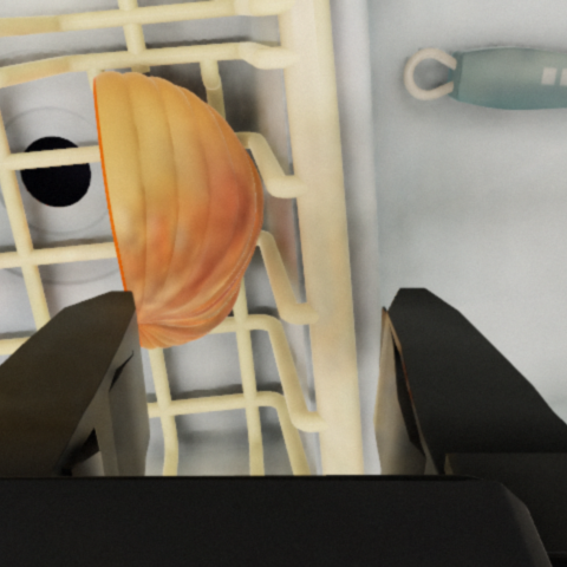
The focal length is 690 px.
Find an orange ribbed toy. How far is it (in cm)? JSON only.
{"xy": [187, 182], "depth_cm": 12.6}
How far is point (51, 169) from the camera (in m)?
0.21
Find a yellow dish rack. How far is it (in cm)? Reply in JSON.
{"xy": [317, 216], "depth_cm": 12.5}
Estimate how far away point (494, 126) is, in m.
0.19
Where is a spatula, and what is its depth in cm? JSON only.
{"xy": [536, 78], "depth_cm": 17.3}
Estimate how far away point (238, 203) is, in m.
0.13
